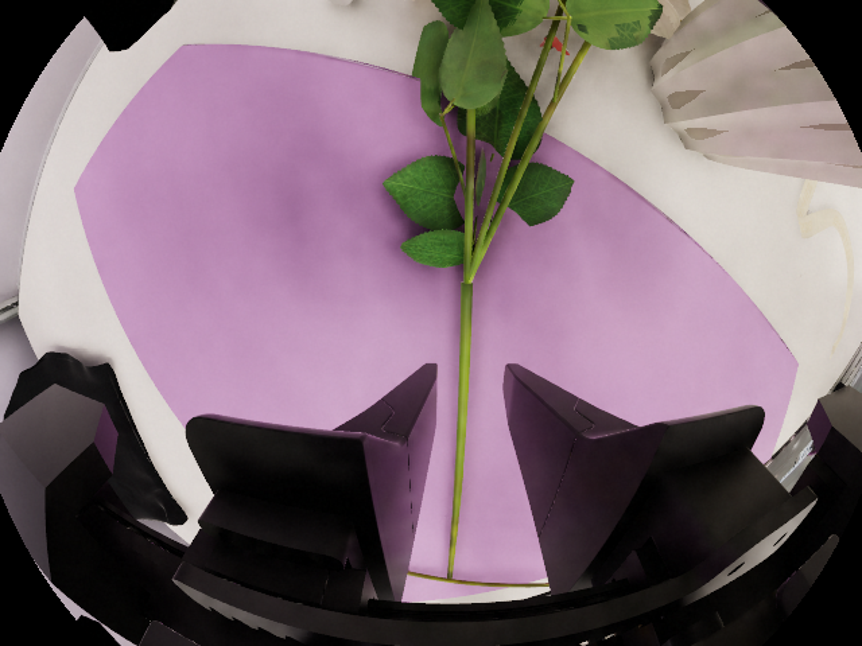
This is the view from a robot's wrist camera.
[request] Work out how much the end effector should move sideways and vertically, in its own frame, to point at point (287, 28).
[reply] 0.086 metres to the left / 0.158 metres up
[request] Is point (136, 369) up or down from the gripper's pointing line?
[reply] down
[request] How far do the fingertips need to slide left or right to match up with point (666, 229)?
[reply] 0.105 metres to the right
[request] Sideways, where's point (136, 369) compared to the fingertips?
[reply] 0.247 metres to the left
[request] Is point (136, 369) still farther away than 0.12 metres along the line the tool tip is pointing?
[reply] no
